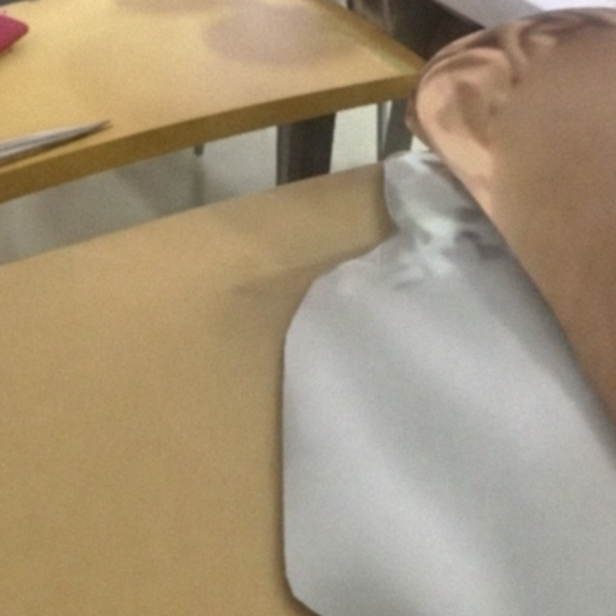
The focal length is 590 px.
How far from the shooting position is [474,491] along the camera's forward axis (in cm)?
18.6

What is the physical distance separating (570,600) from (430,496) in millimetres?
61

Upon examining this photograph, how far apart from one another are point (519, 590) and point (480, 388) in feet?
0.24

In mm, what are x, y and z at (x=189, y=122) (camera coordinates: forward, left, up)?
(394, 83, 128)

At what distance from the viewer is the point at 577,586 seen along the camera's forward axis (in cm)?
16.7

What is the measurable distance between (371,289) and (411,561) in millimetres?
126

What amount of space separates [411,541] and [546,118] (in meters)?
0.18

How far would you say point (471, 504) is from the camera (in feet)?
0.60

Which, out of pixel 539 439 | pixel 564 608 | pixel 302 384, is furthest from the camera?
pixel 302 384

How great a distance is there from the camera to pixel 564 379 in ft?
0.68

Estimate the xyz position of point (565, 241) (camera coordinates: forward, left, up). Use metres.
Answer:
(0.215, -0.100, 0.025)

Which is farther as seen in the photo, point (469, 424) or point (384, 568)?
point (469, 424)

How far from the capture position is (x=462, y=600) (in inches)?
6.55

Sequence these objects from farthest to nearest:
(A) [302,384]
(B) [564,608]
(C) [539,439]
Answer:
(A) [302,384], (C) [539,439], (B) [564,608]

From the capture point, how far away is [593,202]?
0.679 feet

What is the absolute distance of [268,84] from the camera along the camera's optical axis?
431mm

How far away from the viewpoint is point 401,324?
0.802 feet

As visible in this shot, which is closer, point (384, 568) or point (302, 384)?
point (384, 568)

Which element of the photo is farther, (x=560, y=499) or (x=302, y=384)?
(x=302, y=384)

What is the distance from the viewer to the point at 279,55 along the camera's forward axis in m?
0.47

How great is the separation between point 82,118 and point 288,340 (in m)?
0.25

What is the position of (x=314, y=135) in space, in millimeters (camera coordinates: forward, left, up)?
(538, -6, 161)

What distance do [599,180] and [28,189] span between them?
1.119ft
